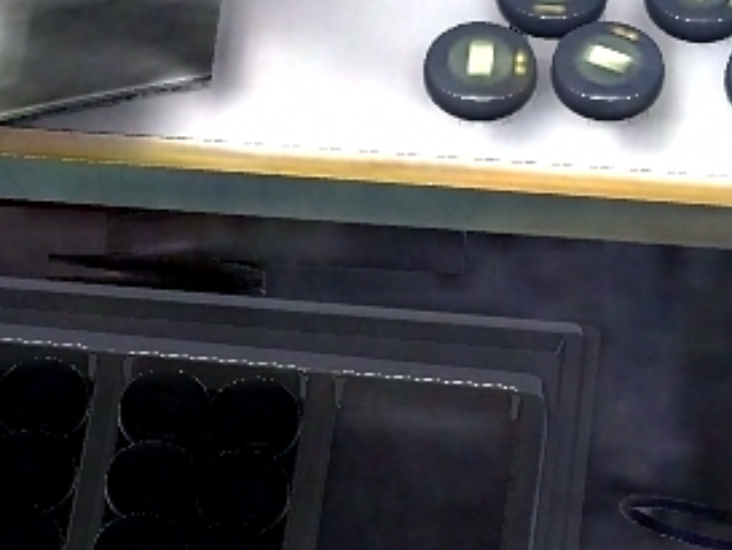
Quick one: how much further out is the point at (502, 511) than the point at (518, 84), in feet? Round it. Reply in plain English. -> From the viewpoint, the point at (502, 511) is farther than the point at (518, 84) by approximately 1 foot.
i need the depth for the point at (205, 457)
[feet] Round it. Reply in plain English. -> The point at (205, 457) lies at roughly 7 feet from the camera.
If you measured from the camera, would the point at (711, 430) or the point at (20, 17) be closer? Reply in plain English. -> Looking at the point at (711, 430) and the point at (20, 17), what sits nearer the lens is the point at (20, 17).
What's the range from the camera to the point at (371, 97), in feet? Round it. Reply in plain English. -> The distance from the camera to the point at (371, 97) is 5 feet.
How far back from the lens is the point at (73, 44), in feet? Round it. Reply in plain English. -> The distance between the camera and the point at (73, 44) comes out to 5 feet.
